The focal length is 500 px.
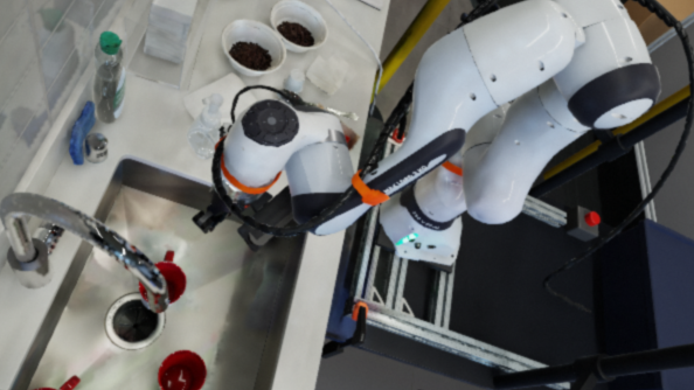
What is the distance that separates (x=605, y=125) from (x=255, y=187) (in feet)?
1.527

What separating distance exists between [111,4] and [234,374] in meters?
0.786

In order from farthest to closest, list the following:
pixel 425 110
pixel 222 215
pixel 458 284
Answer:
pixel 458 284 > pixel 222 215 > pixel 425 110

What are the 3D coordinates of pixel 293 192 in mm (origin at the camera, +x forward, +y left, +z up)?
(694, 73, 4)

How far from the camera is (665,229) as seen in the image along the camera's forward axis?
4.651ft

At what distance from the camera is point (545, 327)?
1323mm

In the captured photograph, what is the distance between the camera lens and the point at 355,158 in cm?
124.6

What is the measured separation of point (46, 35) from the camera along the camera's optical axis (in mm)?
712

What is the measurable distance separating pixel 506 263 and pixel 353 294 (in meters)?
0.487

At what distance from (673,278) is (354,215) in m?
1.126

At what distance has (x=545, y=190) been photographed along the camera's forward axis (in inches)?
55.95

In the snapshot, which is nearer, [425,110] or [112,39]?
[425,110]

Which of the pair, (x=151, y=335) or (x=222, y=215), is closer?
(x=222, y=215)

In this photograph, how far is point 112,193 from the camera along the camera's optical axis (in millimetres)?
1081

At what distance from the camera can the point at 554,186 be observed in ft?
4.571

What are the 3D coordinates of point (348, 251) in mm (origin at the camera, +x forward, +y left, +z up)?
(1180, -4, -132)

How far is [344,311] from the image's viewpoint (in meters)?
1.112
